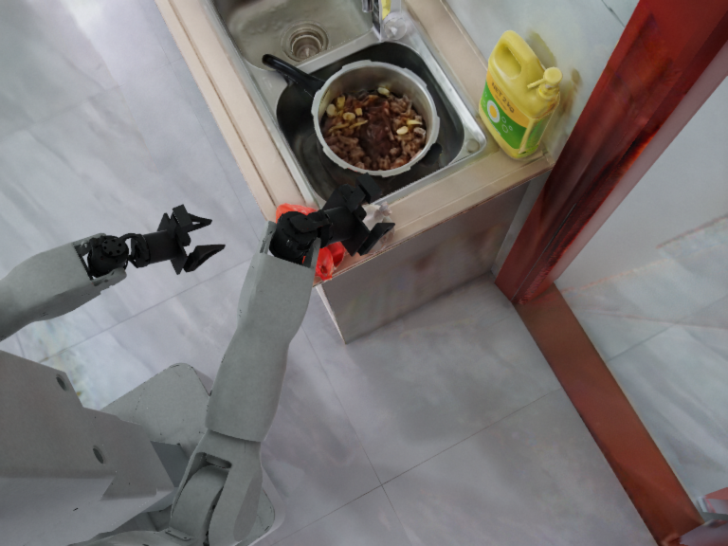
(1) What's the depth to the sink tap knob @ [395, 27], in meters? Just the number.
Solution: 1.35
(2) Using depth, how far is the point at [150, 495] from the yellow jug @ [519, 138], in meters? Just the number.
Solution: 0.95
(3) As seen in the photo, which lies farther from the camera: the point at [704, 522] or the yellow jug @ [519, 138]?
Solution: point at [704, 522]
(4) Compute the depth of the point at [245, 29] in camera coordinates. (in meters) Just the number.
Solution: 1.66
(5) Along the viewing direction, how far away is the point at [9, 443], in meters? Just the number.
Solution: 0.71
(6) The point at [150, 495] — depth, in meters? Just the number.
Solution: 1.23
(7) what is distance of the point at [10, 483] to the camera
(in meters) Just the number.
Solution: 0.70
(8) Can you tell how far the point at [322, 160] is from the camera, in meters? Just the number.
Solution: 1.46
